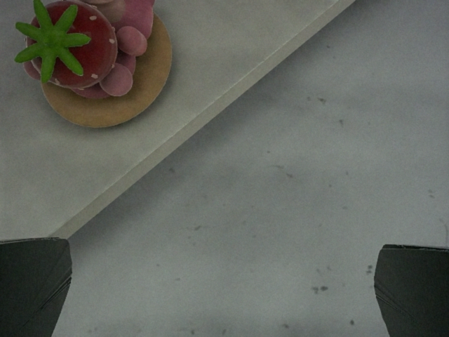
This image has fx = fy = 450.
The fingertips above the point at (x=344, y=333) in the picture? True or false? True.
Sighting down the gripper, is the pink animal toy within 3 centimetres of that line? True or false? False.
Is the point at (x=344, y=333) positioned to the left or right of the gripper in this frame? Right.
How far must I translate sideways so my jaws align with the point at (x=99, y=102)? Left: 4.8 centimetres.
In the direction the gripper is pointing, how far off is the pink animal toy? Around 6.9 centimetres.
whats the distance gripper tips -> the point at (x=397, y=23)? Around 24.0 centimetres.
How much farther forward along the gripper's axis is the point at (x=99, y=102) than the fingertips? Around 7.9 centimetres.
